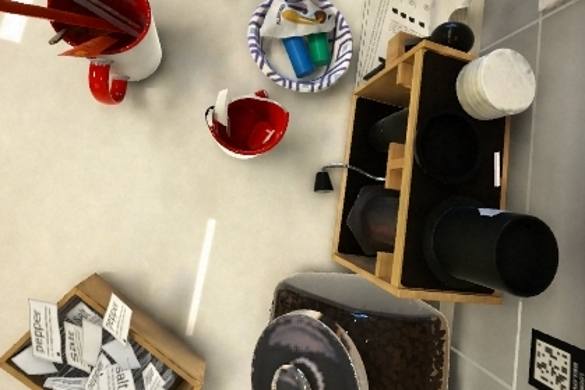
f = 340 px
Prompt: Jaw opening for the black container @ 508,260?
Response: 2.6 in

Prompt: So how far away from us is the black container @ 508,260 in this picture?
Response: 11.2 in

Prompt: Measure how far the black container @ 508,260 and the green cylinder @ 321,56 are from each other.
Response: 13.8 in

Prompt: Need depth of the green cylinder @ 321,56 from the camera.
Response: 19.5 in

